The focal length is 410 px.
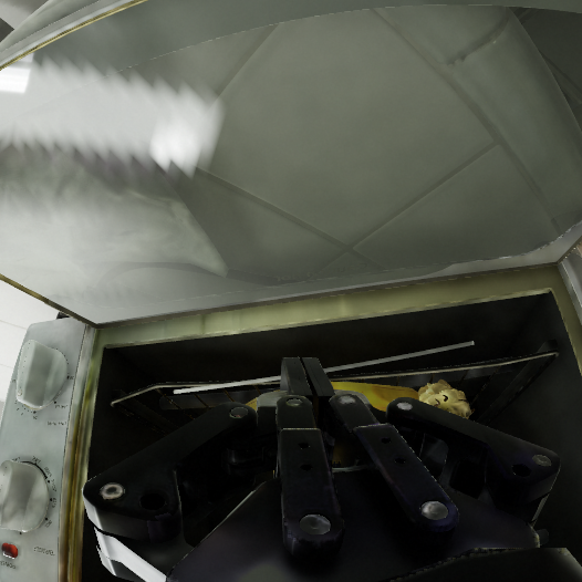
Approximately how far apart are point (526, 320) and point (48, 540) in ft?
1.025

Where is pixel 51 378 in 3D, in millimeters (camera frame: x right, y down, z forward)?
(-141, 51, 207)

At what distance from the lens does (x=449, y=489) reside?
0.088 m

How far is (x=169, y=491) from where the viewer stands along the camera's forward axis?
80 millimetres

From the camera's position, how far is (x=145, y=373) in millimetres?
276

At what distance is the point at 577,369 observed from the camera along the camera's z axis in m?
0.177

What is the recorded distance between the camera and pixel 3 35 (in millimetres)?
81

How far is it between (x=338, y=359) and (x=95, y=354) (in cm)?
15.5

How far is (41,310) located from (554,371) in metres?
0.351

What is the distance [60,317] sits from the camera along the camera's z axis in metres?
0.263

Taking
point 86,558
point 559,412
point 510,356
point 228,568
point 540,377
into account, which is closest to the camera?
point 228,568

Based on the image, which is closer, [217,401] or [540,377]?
[540,377]

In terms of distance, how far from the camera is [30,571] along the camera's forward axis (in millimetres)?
149

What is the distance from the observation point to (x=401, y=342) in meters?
0.251

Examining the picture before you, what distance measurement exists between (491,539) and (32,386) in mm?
230

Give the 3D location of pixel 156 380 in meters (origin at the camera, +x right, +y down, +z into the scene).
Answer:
(-0.100, 0.066, 0.287)

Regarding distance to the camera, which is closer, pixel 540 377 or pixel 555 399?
pixel 555 399

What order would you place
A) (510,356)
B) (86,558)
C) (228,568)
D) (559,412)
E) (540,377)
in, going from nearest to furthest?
(228,568)
(86,558)
(559,412)
(540,377)
(510,356)

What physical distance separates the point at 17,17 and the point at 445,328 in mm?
267

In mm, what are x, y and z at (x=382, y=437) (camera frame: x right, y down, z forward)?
(24, 38, 99)

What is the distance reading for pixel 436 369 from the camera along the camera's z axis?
0.198 m

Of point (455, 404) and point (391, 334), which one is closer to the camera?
point (455, 404)

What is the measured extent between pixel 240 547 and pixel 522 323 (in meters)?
0.240
